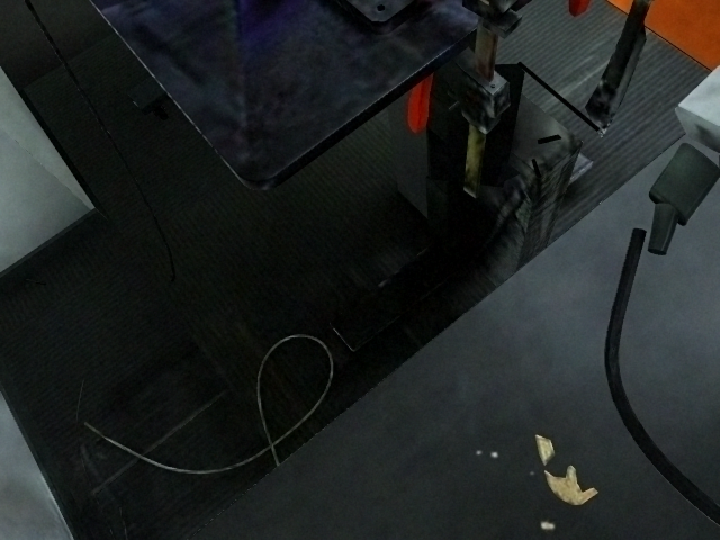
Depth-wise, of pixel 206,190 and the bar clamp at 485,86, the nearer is the bar clamp at 485,86.
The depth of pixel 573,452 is 311 mm.
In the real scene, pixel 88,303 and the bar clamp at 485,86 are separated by 1056 mm, point to point.
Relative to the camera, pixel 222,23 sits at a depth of 456 mm.
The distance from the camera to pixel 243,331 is 1171 mm.
